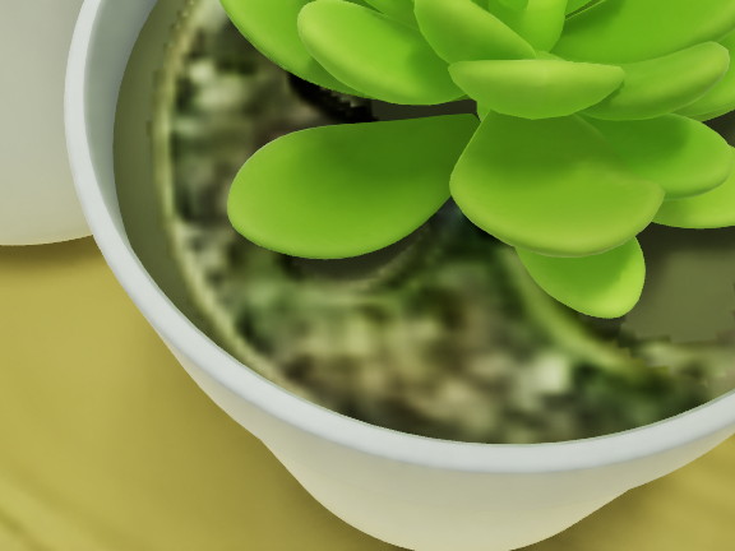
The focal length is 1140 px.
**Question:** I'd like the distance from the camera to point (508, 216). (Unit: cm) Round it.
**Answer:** It's roughly 10 centimeters from the lens.

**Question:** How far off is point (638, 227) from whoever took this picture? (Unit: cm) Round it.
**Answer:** Maybe 10 centimeters.

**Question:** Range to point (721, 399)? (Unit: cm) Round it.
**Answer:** Somewhere near 10 centimeters.

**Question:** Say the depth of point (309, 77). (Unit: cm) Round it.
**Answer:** Somewhere near 11 centimeters.

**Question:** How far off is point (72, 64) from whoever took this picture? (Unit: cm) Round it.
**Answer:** 12 centimeters or so.

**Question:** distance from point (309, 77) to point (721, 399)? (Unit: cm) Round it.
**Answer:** Estimated: 5 centimeters.

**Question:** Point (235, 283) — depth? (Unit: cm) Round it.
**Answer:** Maybe 12 centimeters.

